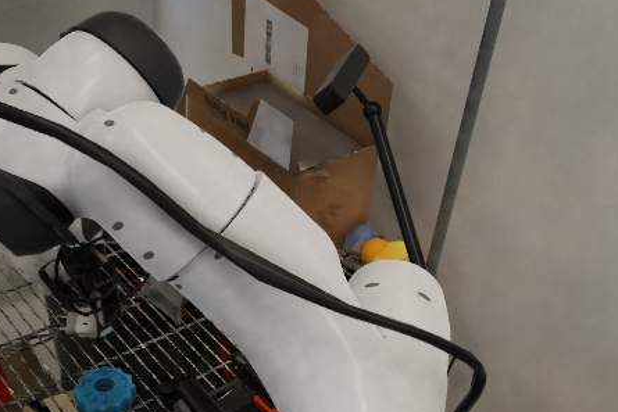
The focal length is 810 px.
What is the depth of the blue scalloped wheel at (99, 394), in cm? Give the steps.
Actual size ~ 8.4 cm
Edges: (73, 394), (135, 394)
Apparent size = 135 - 73 = 62 px
Depth = focal length * actual size / apparent size = 810 * 8.4 / 62 = 109.7 cm
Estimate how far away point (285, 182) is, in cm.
136.9
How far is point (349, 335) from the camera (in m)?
0.589
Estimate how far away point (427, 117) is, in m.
1.499
